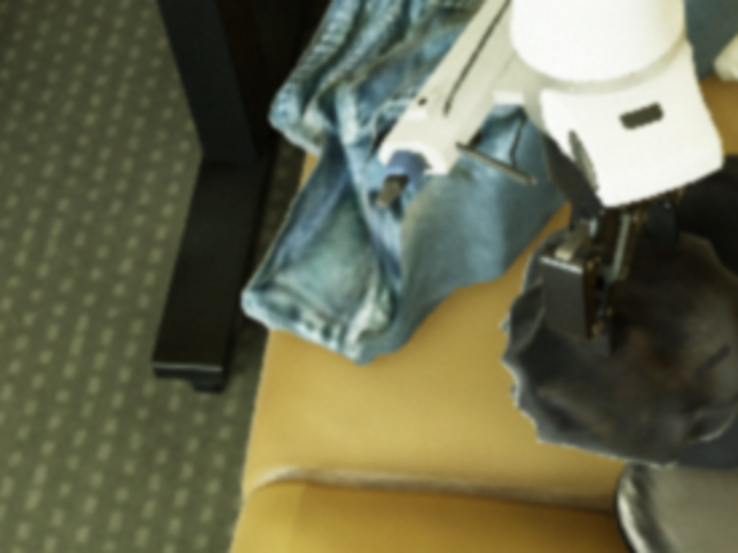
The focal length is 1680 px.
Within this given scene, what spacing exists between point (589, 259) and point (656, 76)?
0.114m

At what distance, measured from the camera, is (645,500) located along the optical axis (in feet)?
3.486

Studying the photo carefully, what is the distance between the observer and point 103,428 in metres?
1.711

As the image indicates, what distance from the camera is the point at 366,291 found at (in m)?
1.221

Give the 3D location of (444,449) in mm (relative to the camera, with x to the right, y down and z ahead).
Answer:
(52, 121, 1176)

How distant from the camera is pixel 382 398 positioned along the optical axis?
1.196 m

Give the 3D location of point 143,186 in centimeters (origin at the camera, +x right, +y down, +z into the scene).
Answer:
(-24.6, -9.8, 188.5)

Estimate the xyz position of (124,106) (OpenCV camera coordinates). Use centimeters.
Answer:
(-27.5, -19.2, 195.6)

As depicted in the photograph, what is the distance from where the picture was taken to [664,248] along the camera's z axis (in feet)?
3.368

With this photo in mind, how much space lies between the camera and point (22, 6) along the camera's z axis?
2063 millimetres

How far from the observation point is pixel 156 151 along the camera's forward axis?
1912mm

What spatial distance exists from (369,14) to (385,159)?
48.6 cm

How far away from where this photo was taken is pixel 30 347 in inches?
69.97

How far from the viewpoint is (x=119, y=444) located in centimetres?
169.8
